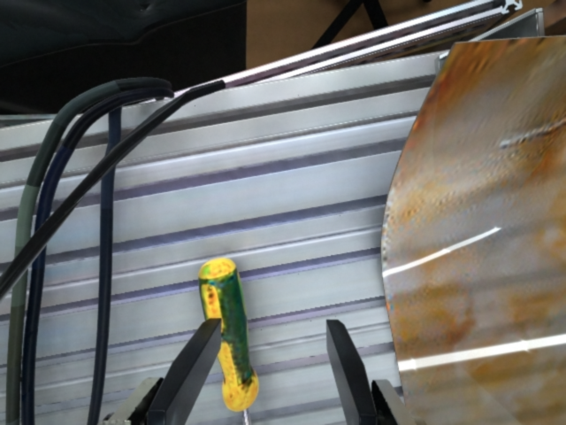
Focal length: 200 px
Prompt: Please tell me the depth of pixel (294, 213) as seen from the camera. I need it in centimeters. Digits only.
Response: 16.2

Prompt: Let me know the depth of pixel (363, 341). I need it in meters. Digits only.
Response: 0.161

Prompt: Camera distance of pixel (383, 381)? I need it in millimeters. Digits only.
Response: 66

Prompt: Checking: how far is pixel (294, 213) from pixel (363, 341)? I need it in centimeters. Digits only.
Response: 11.7

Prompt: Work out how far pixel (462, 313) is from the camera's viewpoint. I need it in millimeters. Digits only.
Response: 159

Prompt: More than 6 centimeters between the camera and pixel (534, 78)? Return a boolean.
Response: true

